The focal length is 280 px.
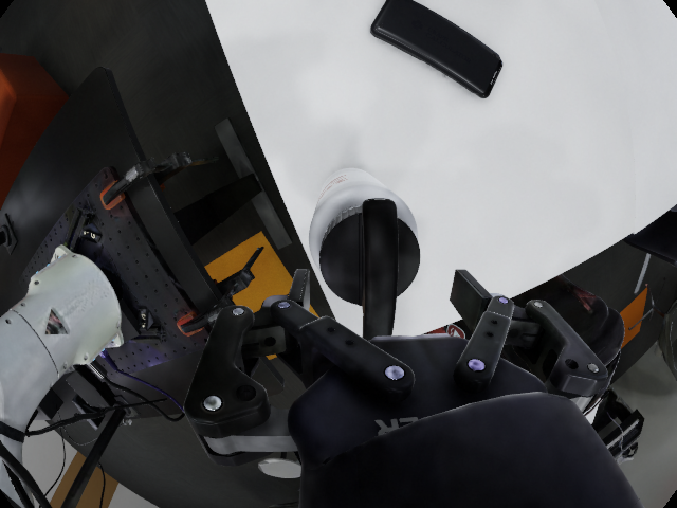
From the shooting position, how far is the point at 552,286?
509mm

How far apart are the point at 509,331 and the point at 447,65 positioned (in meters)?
0.373

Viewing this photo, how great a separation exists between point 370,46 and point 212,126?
0.907 m

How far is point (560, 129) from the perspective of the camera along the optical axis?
36.3 cm

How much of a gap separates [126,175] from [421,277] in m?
0.456

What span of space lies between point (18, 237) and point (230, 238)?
2.912 feet

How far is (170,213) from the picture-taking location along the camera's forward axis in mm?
333

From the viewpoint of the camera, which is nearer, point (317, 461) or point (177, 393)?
point (317, 461)

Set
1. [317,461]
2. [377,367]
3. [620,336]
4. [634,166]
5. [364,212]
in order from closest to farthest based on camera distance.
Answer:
[317,461] < [377,367] < [364,212] < [620,336] < [634,166]

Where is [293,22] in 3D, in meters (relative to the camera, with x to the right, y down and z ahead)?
(-0.065, -0.333, 0.311)

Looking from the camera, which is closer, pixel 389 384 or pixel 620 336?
pixel 389 384

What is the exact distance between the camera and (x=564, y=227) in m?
0.429

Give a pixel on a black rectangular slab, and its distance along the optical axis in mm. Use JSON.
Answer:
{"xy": [461, 59], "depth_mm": 314}

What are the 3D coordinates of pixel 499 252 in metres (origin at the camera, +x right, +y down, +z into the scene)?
(0.284, -0.003, 0.445)

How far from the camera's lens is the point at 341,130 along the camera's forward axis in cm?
37.5

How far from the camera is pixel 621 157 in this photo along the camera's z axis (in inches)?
14.60

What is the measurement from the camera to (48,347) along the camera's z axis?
19.0 cm

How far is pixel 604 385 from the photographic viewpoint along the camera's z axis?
1.155ft
